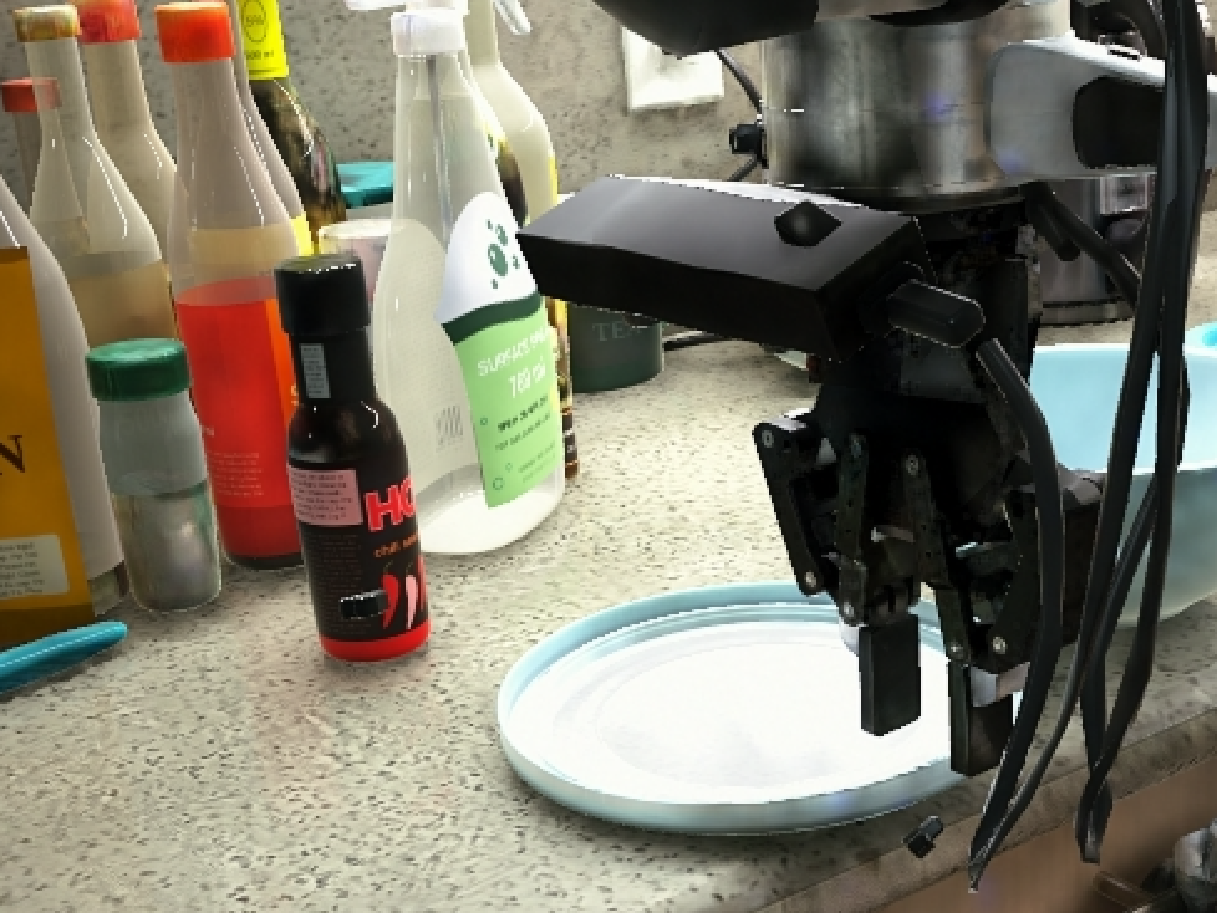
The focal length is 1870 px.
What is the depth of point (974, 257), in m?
0.515
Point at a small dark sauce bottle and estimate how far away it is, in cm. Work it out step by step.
Pixel: (349, 454)
Opposite edges: (328, 336), (378, 661)
Size in pixels = √((378 − 328)² + (661 − 336)²) = 329 px
Real size ≈ 13.0 cm
Distance = focal length × real size / size in pixels = 1870 × 13.0 / 329 = 73.9 cm
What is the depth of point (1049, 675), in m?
0.417
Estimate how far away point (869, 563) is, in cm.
58.6
